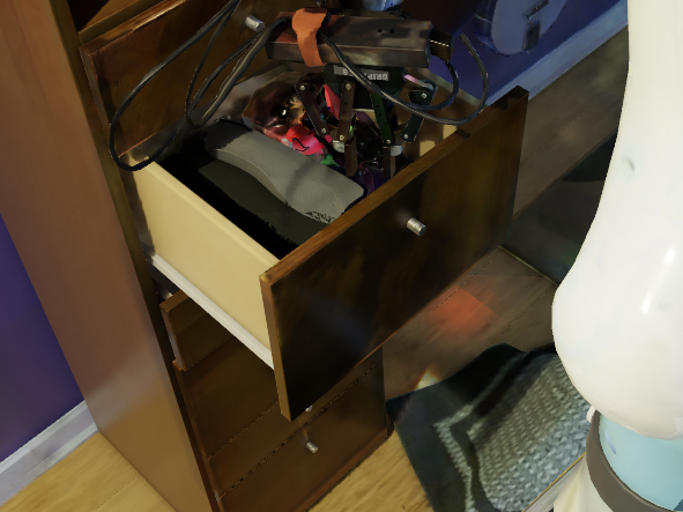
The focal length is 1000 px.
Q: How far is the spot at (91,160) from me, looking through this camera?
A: 98.7 cm.
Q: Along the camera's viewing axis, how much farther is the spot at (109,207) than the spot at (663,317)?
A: 60.6 cm.
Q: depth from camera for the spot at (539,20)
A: 206.6 cm.
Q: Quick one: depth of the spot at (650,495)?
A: 62.2 cm.
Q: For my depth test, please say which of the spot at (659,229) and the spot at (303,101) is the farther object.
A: The spot at (303,101).
